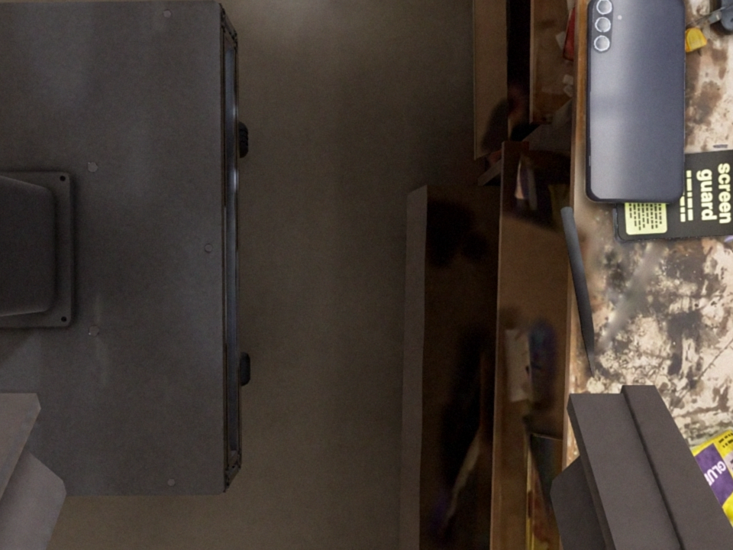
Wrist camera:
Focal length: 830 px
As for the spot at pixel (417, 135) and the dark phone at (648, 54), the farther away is the spot at pixel (417, 135).
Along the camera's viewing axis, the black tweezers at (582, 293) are 637 millimeters out.
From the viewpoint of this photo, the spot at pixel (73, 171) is 951 millimeters away.
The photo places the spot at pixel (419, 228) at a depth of 1191 millimeters.
